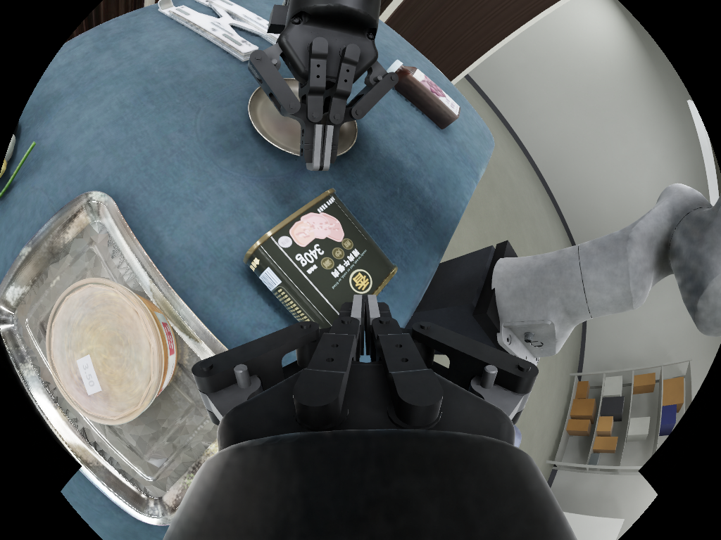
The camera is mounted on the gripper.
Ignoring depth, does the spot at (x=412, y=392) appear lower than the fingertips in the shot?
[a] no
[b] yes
b
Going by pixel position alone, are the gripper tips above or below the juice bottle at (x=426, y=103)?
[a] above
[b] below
b
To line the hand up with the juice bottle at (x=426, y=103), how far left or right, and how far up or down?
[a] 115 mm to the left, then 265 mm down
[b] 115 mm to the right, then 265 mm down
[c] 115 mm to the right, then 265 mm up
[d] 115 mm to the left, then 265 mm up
c
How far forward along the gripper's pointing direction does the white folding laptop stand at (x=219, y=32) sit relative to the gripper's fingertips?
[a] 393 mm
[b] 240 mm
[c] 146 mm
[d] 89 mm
c
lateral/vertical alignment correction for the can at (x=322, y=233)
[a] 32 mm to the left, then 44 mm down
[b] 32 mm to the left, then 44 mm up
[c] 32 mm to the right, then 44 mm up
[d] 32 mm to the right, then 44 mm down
b
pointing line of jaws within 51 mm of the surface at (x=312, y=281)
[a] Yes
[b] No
a
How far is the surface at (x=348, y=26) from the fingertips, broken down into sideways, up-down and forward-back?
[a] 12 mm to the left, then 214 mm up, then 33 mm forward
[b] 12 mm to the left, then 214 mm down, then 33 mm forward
a
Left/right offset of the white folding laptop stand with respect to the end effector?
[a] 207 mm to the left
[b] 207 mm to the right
a
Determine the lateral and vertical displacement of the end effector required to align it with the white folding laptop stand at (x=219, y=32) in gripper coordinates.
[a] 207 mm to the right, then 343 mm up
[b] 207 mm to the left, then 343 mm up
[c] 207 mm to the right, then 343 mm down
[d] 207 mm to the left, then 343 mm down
b
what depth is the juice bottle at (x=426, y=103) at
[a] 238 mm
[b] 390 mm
b
